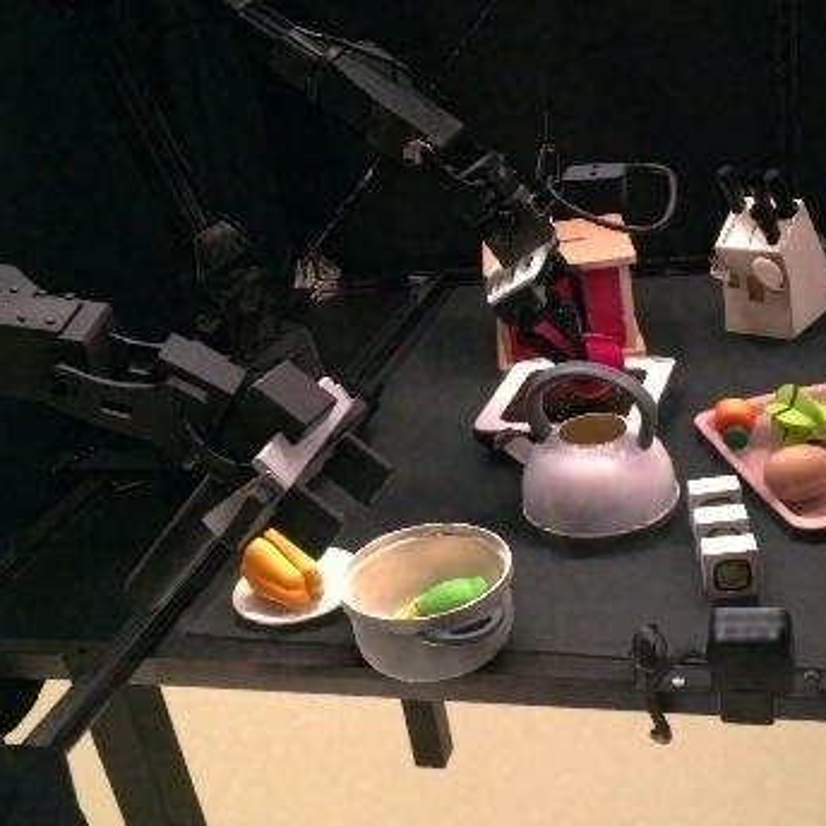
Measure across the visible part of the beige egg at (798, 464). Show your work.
Real size ~ 4.0 cm
Edges: (795, 446), (805, 499)
Size in the image = sqrt((805 - 795)**2 + (499 - 446)**2) = 54 px
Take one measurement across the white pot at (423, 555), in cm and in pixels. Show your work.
Real size ~ 11.0 cm
Edges: (341, 602), (510, 602)
Size in the image = 510 - 341 = 169 px
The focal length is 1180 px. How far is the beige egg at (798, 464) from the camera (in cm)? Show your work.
Distance = focal length * real size / size in the image = 1180 * 4.0 / 54 = 87.4 cm
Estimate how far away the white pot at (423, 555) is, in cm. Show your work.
Distance = focal length * real size / size in the image = 1180 * 11.0 / 169 = 76.8 cm
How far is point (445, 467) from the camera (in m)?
1.036
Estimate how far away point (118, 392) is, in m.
0.501
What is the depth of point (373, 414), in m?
1.104
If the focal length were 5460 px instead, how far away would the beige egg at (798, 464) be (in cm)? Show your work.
Distance = focal length * real size / size in the image = 5460 * 4.0 / 54 = 404.4 cm
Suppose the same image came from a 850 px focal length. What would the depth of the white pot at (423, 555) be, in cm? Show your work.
Distance = focal length * real size / size in the image = 850 * 11.0 / 169 = 55.3 cm
